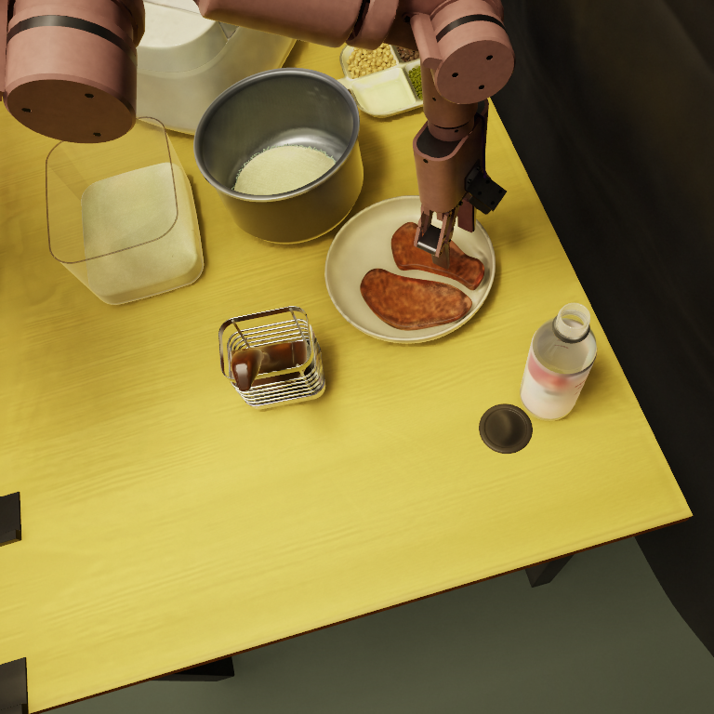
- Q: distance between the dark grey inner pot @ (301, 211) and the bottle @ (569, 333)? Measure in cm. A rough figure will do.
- 38 cm
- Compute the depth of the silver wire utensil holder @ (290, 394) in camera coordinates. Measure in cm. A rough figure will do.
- 78 cm
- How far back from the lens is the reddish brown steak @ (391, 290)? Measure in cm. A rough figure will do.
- 84 cm
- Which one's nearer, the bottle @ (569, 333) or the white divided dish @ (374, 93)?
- the bottle
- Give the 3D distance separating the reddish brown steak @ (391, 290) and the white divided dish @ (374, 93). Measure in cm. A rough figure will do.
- 34 cm
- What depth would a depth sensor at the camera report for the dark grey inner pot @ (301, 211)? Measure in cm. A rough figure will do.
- 83 cm
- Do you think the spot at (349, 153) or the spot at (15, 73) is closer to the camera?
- the spot at (15, 73)
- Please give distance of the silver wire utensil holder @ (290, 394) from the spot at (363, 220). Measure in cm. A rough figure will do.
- 25 cm
